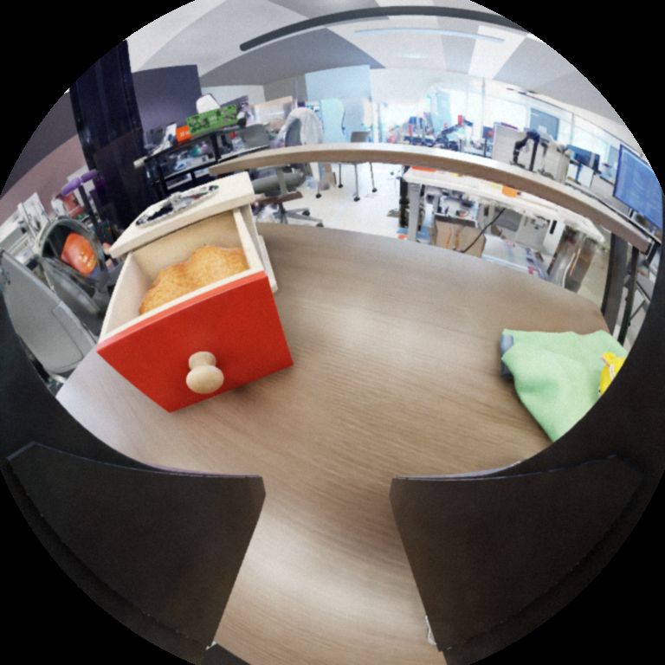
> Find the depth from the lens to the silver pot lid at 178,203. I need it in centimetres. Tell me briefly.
The depth is 18.6 centimeters.
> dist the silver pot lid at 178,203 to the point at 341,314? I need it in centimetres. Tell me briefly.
19.6 centimeters or so.
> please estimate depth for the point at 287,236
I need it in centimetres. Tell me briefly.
35.6 centimeters.
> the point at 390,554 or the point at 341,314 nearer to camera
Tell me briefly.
the point at 390,554
